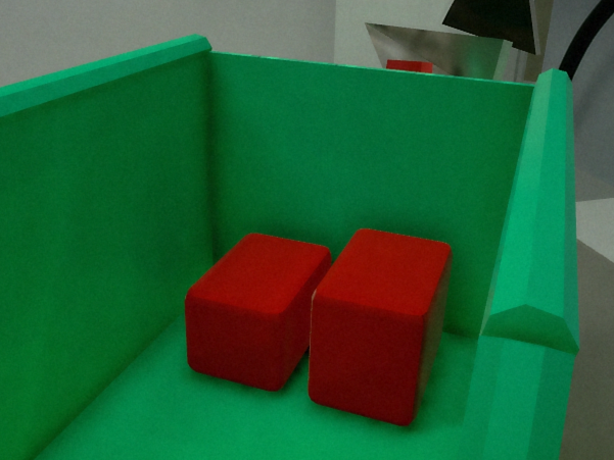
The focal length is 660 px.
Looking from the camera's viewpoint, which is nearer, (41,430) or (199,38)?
(41,430)

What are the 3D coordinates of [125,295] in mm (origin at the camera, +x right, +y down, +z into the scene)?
(-47, 17, 171)

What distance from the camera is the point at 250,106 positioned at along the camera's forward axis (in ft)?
0.63

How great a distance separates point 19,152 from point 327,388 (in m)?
0.09

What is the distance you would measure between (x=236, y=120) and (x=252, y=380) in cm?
7.6

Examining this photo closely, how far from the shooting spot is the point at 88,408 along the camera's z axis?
0.536 feet

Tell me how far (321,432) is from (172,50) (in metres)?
0.10

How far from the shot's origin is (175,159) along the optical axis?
0.18 m

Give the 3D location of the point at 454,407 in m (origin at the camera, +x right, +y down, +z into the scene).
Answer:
(0.037, 0.045, 0.168)

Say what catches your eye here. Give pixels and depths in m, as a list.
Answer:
- red block (256, 328): 0.162 m

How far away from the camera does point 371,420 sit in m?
0.16

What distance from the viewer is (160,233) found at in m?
0.18

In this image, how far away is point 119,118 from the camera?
0.15 meters

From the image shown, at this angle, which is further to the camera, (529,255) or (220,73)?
(220,73)

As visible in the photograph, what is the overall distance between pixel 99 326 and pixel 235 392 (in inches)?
1.50

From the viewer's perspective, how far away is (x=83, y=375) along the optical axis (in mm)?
160

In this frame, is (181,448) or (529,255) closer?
(529,255)

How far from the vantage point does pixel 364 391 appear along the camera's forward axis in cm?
15.8
